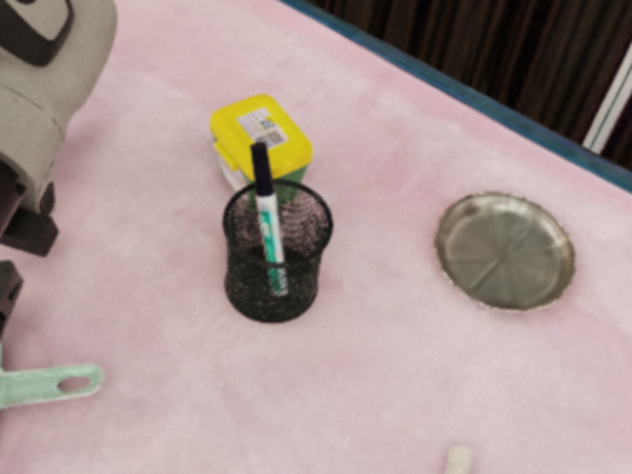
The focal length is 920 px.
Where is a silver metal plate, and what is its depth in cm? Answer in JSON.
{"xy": [500, 254], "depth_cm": 89.2}
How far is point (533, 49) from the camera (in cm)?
136.5
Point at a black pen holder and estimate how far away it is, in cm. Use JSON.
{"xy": [247, 297], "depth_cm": 78.8}
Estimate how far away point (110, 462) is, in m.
0.719
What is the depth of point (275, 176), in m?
0.819
